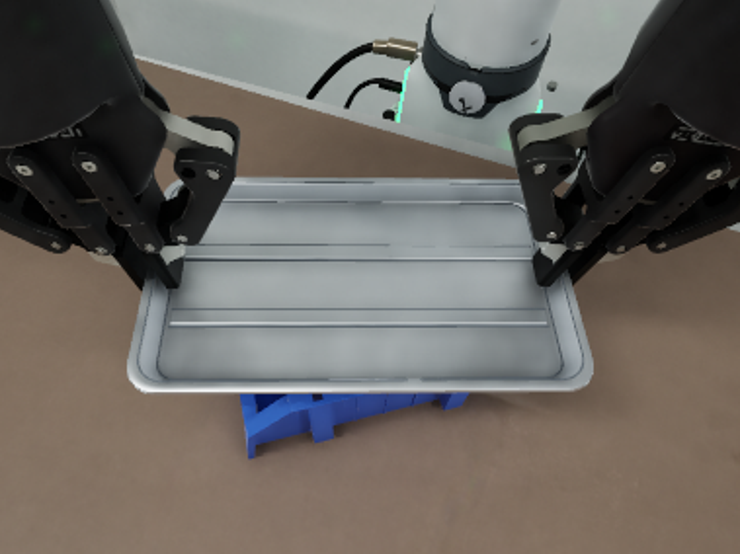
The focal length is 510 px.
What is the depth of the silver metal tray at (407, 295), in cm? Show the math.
Actual size ≈ 23.5 cm
Edges: (144, 285), (572, 285)
Size in pixels = 572 - 144 = 428 px
Depth = focal length * actual size / size in pixels = 510 * 23.5 / 428 = 28.0 cm
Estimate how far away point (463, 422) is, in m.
0.353
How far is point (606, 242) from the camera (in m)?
0.263
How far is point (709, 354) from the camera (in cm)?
38.1
